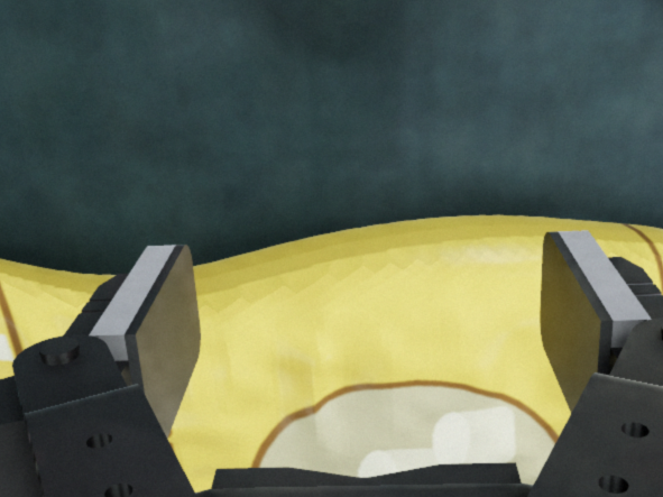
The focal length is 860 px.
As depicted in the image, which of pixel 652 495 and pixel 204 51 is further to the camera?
pixel 204 51

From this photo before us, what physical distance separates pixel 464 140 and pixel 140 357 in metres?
0.14

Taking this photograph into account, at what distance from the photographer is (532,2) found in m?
0.21

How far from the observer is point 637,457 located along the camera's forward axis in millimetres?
77

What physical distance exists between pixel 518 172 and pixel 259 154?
0.234ft

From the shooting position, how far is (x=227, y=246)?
253 millimetres

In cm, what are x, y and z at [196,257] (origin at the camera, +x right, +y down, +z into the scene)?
(-4.0, 0.3, 25.5)

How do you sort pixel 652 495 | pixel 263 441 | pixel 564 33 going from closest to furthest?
1. pixel 652 495
2. pixel 564 33
3. pixel 263 441

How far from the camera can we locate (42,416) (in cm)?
8.8

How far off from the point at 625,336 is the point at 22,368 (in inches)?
3.08

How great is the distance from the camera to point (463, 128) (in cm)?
23.1

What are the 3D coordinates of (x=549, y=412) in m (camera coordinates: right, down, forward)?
(0.059, 0.044, 0.234)

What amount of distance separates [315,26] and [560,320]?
111 mm

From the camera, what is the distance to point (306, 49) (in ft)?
0.72

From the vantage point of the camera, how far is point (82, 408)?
0.09 m

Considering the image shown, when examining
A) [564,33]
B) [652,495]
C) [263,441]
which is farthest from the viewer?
[263,441]

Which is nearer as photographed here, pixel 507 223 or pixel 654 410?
pixel 654 410

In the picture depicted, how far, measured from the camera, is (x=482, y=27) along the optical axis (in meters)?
0.22

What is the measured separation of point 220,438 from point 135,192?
0.07m

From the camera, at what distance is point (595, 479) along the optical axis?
74 mm

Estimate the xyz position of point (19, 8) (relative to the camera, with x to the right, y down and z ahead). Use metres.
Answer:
(-0.078, -0.060, 0.217)

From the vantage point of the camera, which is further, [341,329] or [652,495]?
[341,329]

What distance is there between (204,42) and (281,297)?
68 mm
